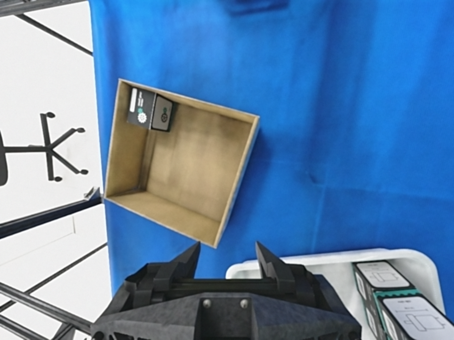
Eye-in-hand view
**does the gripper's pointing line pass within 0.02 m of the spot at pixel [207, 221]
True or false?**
False

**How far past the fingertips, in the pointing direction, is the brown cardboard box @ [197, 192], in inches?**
4.5 in

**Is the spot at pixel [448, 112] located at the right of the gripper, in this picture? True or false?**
True

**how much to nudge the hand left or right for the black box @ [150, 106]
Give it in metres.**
Left by 0.125 m

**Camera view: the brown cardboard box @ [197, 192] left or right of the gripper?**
Left

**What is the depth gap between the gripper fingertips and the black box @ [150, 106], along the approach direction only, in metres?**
0.058 m

